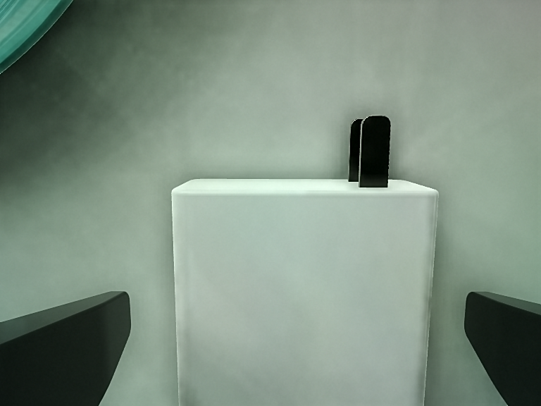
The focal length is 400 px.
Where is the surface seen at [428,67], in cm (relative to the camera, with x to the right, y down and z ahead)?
(4.2, -3.6, 10.5)

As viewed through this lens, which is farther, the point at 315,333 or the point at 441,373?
the point at 441,373

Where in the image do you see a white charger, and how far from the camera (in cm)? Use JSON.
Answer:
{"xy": [328, 258], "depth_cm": 8.6}

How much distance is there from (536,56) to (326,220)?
74 millimetres

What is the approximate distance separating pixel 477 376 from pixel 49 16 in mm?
145

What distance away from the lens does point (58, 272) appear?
114 mm

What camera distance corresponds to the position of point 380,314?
0.088m

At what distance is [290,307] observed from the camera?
0.288 ft

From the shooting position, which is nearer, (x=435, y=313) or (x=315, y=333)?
(x=315, y=333)

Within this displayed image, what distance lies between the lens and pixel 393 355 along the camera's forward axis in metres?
0.090

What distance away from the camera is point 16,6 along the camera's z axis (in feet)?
0.278

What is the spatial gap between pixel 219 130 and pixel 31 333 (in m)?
0.065

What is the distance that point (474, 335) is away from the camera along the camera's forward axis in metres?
0.090

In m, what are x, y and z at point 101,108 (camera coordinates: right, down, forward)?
(-0.045, -0.025, 0.106)

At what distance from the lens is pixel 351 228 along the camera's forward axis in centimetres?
8.5

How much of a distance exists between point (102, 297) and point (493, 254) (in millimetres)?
103

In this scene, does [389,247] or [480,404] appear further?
[480,404]

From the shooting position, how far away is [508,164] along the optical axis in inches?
4.28
